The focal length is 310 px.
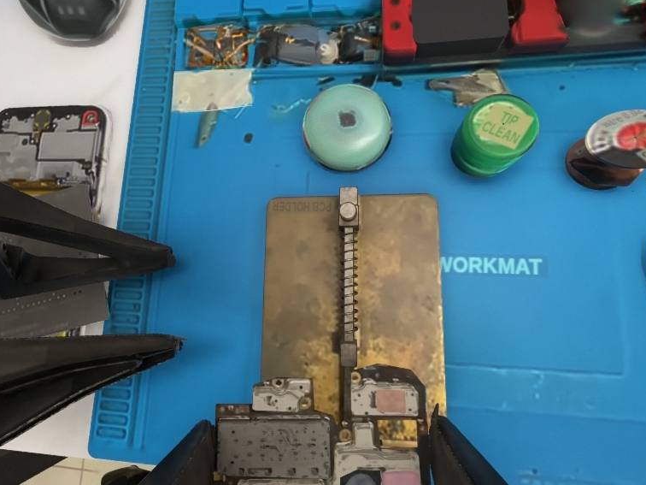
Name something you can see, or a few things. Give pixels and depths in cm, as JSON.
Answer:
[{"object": "opened phone", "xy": [81, 133], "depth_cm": 18.0}, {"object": "copper wire spool", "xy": [645, 139], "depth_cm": 12.4}, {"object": "phone motherboard", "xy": [337, 480], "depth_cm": 8.6}, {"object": "mint green round disc", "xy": [349, 120], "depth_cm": 15.2}]

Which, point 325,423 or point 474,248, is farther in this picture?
point 474,248

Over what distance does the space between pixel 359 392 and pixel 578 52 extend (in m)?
0.180

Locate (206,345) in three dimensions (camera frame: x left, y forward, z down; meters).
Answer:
(0.059, 0.154, 0.052)

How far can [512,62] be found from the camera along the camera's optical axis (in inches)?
5.96

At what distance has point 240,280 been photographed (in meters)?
0.158

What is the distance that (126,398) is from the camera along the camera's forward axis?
154 millimetres

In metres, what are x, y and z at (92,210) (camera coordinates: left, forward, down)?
(0.129, 0.172, -0.017)

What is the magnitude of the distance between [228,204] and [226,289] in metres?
0.045

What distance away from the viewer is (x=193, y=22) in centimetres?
18.0

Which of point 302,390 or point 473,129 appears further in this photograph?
point 473,129

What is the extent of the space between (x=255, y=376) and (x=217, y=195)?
0.096 m

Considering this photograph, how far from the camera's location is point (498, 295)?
0.142 meters

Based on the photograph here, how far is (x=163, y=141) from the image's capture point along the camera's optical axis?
176 mm

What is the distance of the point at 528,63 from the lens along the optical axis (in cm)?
15.3

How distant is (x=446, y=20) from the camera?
14.5 cm

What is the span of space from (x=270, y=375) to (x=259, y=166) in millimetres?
107

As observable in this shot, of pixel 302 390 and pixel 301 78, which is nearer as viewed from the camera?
pixel 302 390
